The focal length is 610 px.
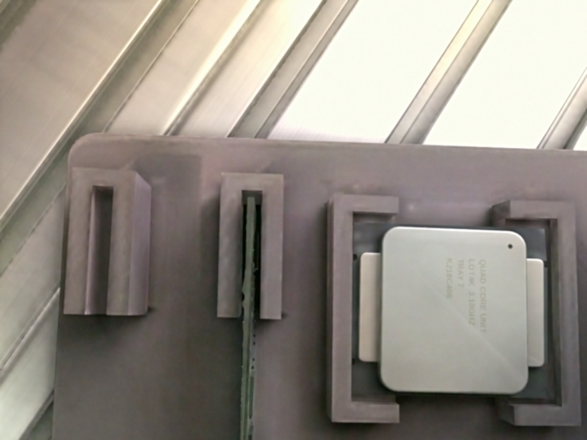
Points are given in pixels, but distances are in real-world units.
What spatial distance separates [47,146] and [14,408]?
7.5 cm

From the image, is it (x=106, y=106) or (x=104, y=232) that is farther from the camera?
(x=106, y=106)

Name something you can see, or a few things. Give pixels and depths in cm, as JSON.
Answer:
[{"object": "green memory stick", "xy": [245, 435], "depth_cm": 13.6}, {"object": "silver cpu", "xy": [442, 287], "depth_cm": 15.7}]

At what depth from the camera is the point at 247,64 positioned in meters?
0.184

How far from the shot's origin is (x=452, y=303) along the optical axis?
156 millimetres

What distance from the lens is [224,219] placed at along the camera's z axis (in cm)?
14.6

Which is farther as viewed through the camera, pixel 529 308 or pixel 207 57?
pixel 207 57

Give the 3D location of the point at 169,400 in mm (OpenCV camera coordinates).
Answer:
(-34, 49, 164)

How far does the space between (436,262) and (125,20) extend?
0.116 metres

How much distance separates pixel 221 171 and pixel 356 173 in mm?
39

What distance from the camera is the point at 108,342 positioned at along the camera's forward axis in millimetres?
165

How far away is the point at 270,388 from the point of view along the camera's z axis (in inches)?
6.52

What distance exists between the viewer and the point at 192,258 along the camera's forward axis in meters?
0.169

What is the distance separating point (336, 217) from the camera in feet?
0.523

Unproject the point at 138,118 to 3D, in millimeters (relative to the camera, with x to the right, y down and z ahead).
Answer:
(-46, -30, 181)

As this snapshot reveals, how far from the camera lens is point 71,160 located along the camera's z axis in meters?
0.170

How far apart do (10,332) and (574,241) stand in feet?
0.516
